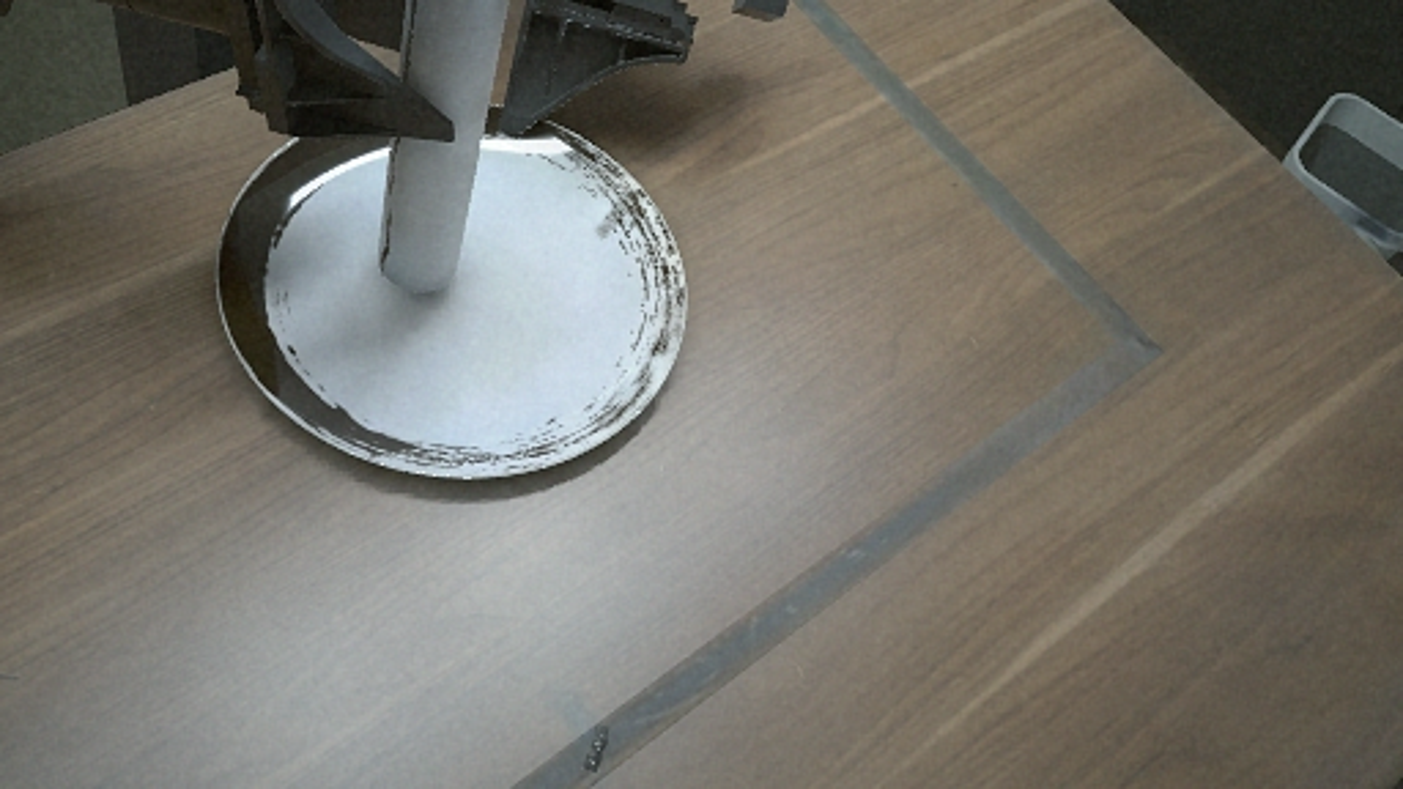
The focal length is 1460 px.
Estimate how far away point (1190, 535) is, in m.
0.862
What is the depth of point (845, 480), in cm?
83.0
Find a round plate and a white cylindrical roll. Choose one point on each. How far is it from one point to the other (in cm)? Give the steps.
Round plate: at (552, 384), depth: about 81.7 cm
White cylindrical roll: at (437, 195), depth: about 75.5 cm
Difference across the image: about 11.1 cm
Depth difference = 81.7 - 75.5 = 6.2 cm
Total distance = sqrt(difference across the image^2 + depth difference^2) = sqrt(11.1^2 + 6.2^2) = 12.7 cm
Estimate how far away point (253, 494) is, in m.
0.748
